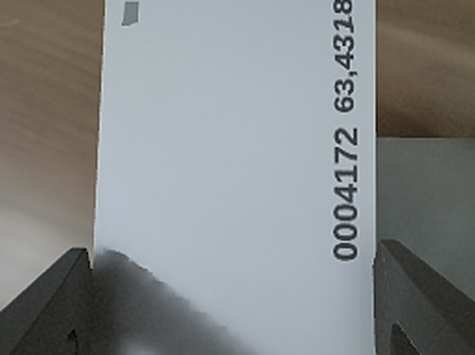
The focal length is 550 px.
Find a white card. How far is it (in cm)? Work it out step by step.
Pixel: (214, 289)
Edge pixels: (95, 213), (375, 213)
Size in pixels = 375 - 95 = 280 px
Physical size ≈ 5.4 cm
Distance = focal length × physical size / size in pixels = 550 × 5.4 / 280 = 10.6 cm
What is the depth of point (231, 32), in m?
0.109
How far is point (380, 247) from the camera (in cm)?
9.8
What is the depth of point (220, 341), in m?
0.103
